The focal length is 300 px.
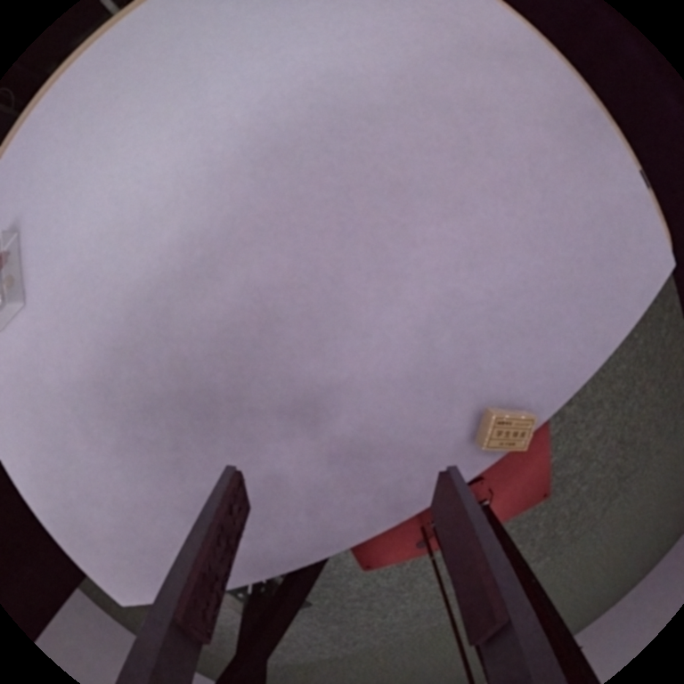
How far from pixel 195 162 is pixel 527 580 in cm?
67.0

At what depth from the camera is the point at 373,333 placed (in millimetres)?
145

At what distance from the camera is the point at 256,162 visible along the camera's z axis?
13.2cm

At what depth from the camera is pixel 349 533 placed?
0.163 meters

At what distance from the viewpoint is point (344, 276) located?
141 millimetres

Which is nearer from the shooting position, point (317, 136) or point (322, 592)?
point (317, 136)

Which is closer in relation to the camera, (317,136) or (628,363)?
(317,136)

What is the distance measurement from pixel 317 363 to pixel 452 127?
151 mm

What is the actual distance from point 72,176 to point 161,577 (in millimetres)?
345

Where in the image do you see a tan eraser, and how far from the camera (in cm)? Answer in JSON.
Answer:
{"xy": [503, 430], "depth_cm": 14.1}

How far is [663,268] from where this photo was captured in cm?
13.6

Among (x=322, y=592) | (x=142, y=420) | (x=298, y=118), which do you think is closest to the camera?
(x=298, y=118)

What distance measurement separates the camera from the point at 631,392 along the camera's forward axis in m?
0.847

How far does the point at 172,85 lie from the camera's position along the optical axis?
0.121 meters

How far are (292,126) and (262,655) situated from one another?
1.184 m

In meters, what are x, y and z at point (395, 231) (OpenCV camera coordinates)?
(0.026, -0.054, 0.137)

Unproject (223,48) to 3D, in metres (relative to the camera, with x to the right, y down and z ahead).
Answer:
(-0.079, -0.196, 0.117)

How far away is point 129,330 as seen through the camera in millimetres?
144
